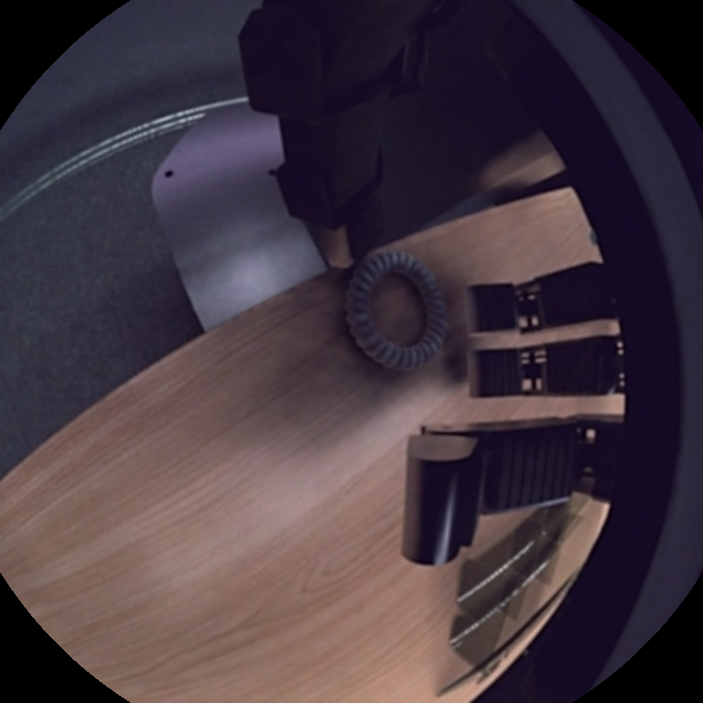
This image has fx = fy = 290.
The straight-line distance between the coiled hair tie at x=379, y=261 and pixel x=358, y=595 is 6 in.
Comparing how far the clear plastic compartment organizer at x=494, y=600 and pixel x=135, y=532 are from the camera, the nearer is pixel x=135, y=532.
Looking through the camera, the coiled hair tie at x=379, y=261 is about 5 in away.
